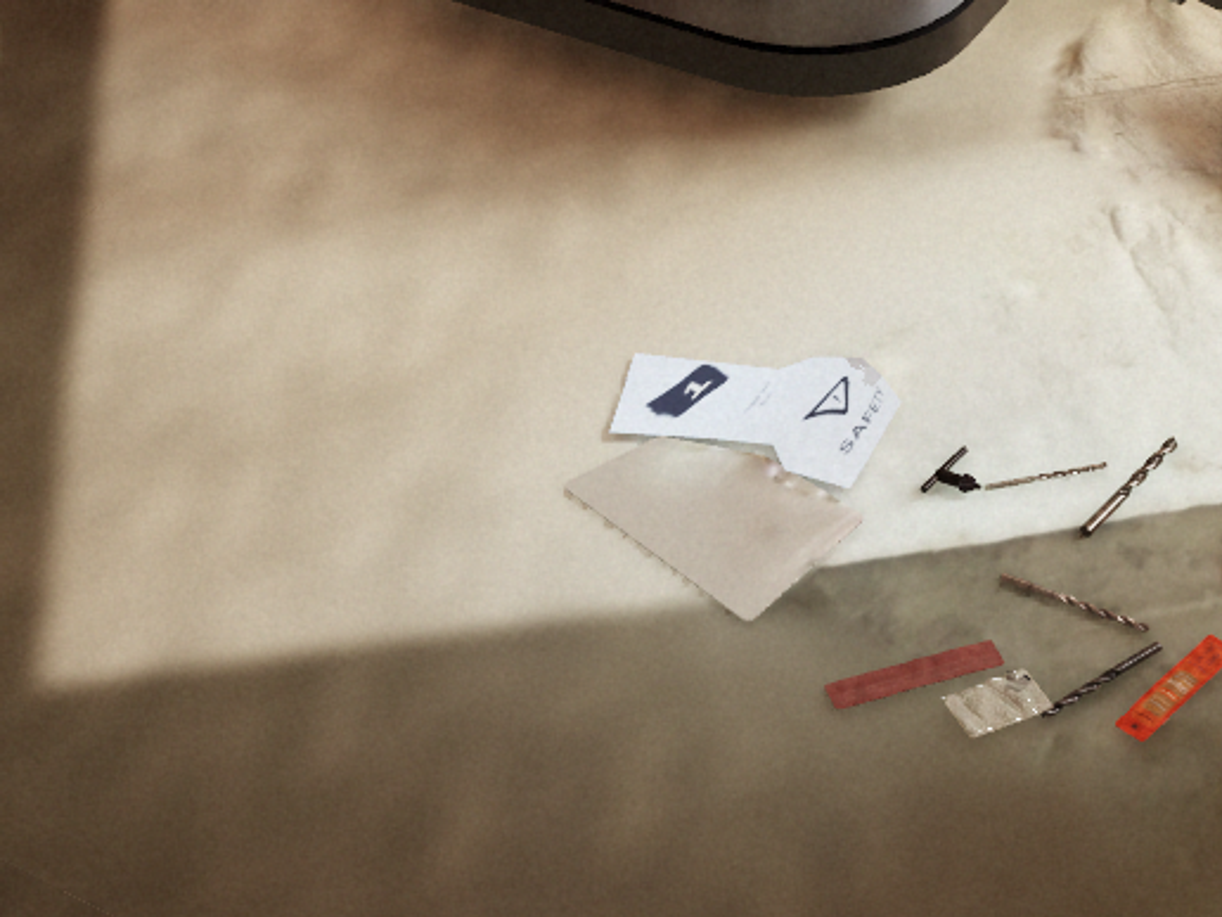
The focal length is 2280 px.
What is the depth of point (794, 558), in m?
1.553
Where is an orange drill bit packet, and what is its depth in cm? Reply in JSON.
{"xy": [1190, 676], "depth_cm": 147.0}
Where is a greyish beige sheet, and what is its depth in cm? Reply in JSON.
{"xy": [742, 520], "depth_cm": 158.1}
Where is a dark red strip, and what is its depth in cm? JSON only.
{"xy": [860, 695], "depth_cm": 146.1}
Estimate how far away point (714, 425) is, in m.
1.652
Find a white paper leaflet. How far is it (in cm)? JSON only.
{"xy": [830, 394], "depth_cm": 167.8}
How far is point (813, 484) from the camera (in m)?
1.607
